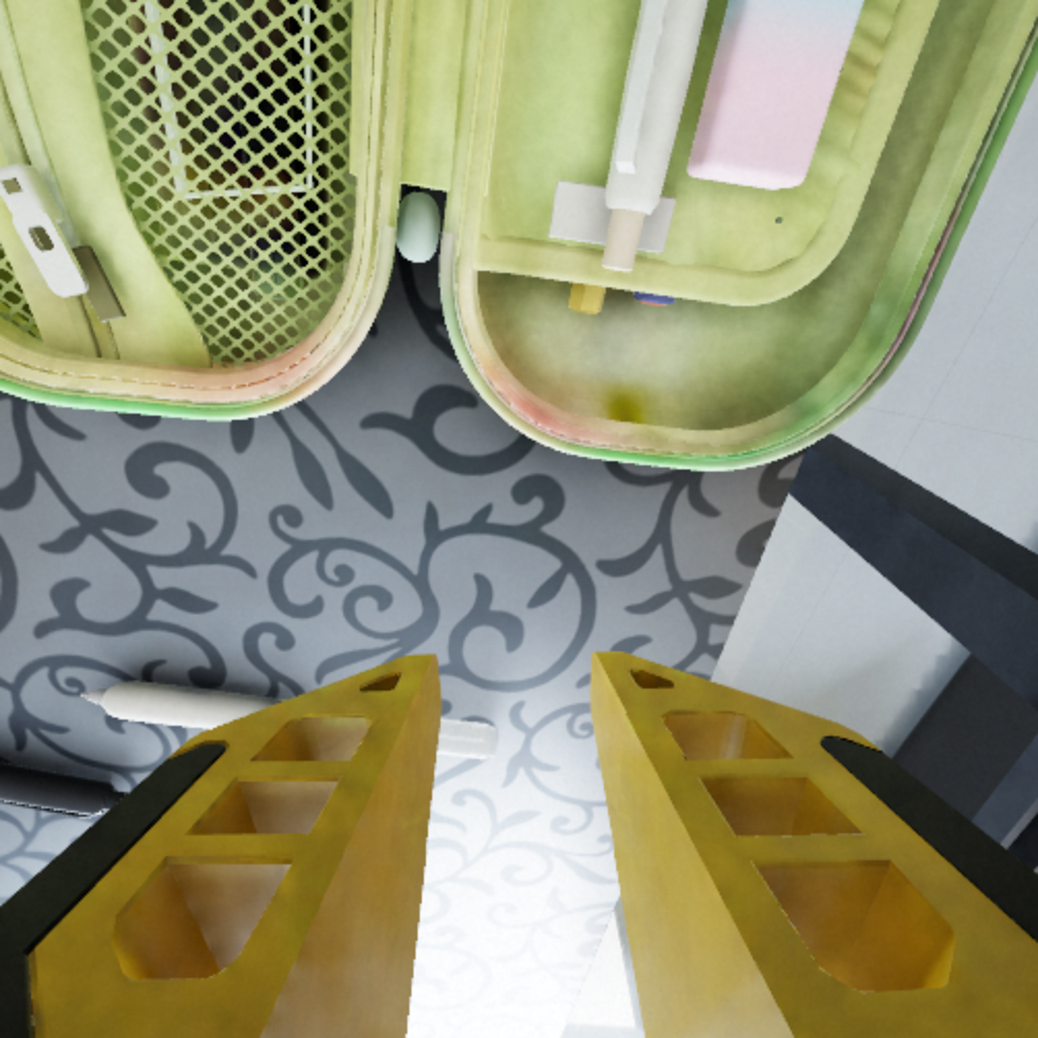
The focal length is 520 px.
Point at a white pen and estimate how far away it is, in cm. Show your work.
Position in the image: (631, 176)
Edge pixels: (628, 62), (690, 75)
Apparent span = √((690 − 628)² + (75 − 62)²) = 63 px
True span ≈ 1.1 cm
Depth = focal length × true span ÷ apparent span = 520 × 1.1 ÷ 63 = 9.1 cm
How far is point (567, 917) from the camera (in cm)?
24.8
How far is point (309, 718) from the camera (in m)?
0.07
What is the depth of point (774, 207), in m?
0.11
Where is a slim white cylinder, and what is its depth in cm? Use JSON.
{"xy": [199, 701], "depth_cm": 17.3}
